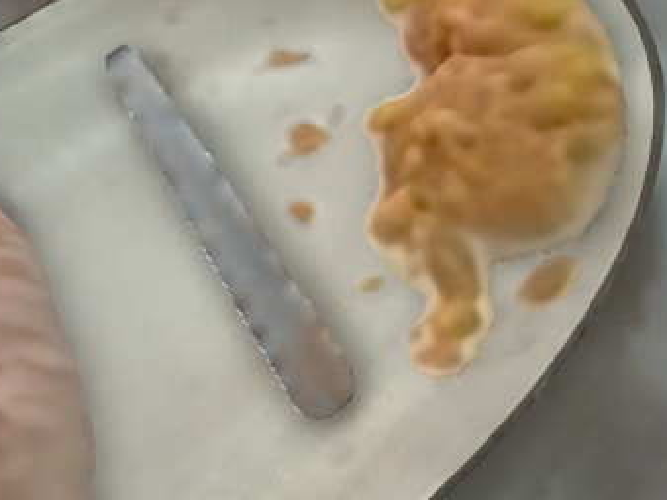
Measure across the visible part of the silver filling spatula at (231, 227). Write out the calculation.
Actual size ≈ 1.6 cm
Endpoints: (202, 245), (251, 215)
Apparent size = √((251 - 202)² + (245 - 215)²) = 57 px
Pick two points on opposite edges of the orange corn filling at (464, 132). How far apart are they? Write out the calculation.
Actual size ≈ 6.6 cm
Endpoints: (377, 154), (623, 94)
Apparent size = √((623 - 377)² + (154 - 94)²) = 253 px
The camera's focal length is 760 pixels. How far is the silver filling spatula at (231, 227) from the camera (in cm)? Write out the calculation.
Distance from the camera = focal length · actual size / apparent size = 760 · 1.6 / 57 = 21.3 cm
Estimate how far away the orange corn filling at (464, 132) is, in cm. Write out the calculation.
Distance from the camera = focal length · actual size / apparent size = 760 · 6.6 / 253 = 19.8 cm
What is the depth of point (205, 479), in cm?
18.4
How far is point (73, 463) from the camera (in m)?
0.189
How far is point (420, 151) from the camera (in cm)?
20.5
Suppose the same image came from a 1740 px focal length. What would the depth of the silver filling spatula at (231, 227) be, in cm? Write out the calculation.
Distance from the camera = focal length · actual size / apparent size = 1740 · 1.6 / 57 = 48.8 cm
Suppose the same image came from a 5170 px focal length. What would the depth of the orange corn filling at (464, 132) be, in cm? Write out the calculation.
Distance from the camera = focal length · actual size / apparent size = 5170 · 6.6 / 253 = 134.9 cm
